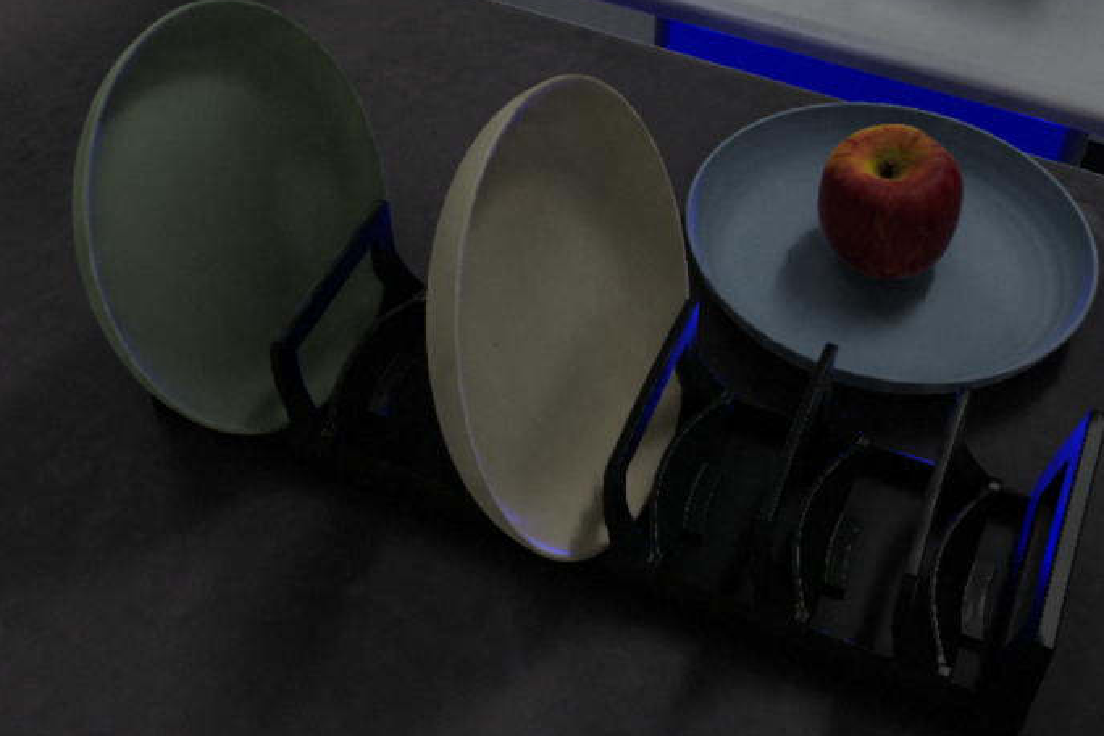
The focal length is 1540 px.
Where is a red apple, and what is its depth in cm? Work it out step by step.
Pixel: (893, 186)
Edge pixels: (890, 124), (890, 278)
Size in pixels = 278 - 124 = 154 px
Physical size: about 7.5 cm
Depth = focal length * physical size / size in pixels = 1540 * 7.5 / 154 = 75.0 cm
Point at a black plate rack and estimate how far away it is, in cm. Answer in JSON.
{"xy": [723, 533], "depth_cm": 66.0}
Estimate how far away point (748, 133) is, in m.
0.82
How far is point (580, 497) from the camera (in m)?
0.66
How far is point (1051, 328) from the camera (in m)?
0.73
